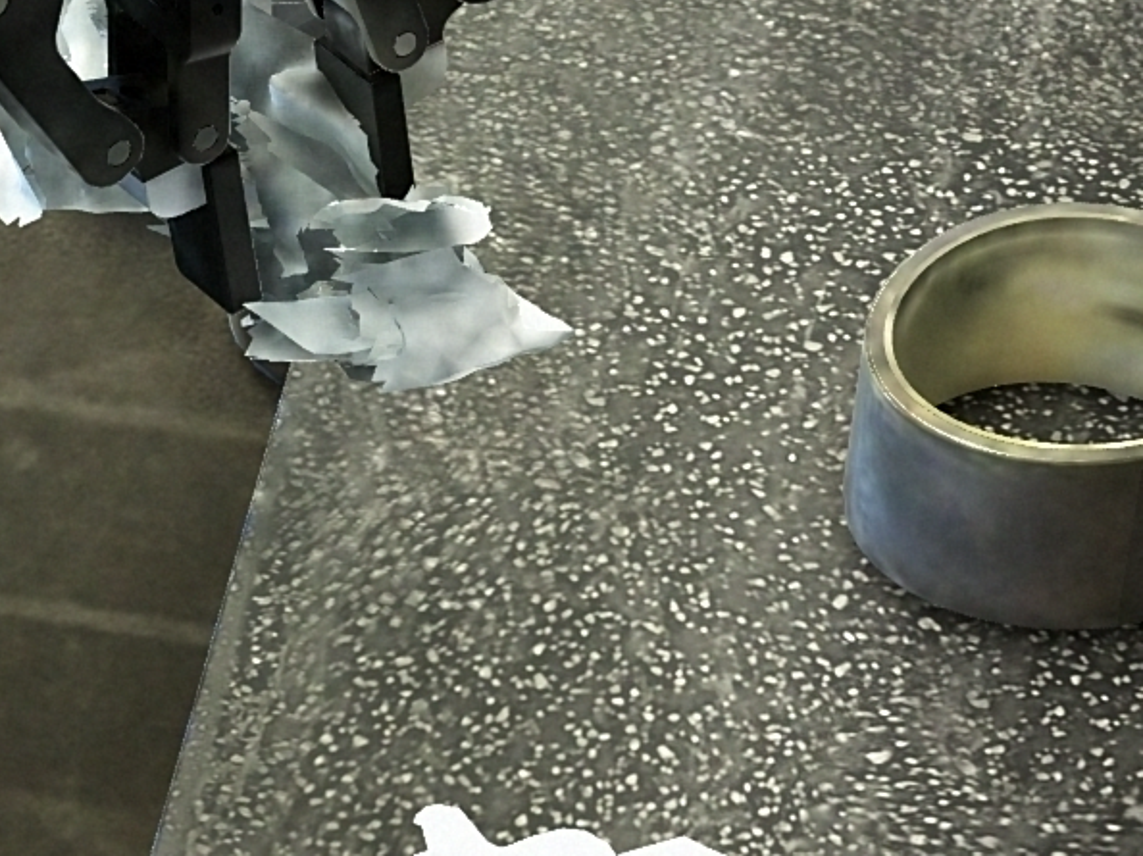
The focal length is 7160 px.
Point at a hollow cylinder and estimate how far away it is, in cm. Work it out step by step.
Location: (1018, 291)
Opposite edges: (992, 213), (992, 620)
Span in the image = 620 - 213 = 407 px
True span ~ 8.6 cm
Distance = focal length * true span / span in the image = 7160 * 8.6 / 407 = 151.3 cm
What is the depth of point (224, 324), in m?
2.78
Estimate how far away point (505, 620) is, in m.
1.47
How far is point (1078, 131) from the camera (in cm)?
157.8
